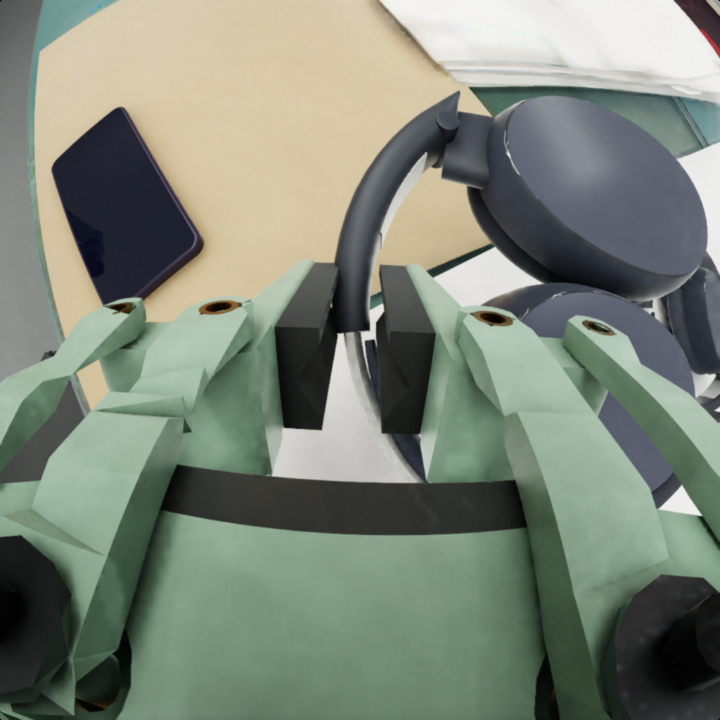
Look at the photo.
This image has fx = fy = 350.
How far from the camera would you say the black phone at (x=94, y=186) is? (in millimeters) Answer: 178 millimeters
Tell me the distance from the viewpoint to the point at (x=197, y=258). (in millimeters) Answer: 195 millimeters
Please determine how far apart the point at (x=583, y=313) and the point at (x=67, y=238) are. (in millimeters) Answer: 309 millimeters
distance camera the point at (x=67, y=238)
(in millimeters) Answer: 185 millimeters
